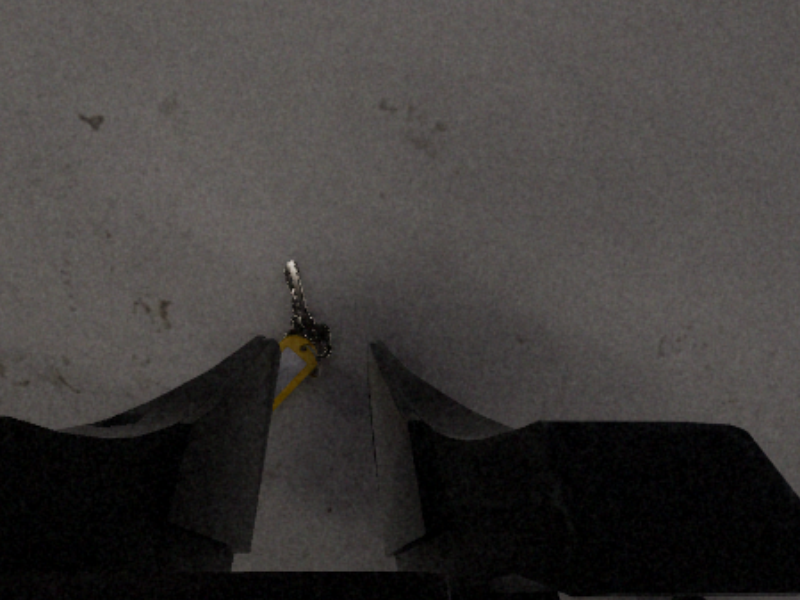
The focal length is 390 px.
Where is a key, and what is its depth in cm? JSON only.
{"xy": [294, 355], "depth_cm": 19.8}
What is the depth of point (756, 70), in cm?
20.6
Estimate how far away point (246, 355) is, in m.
0.121
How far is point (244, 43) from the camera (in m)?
0.190
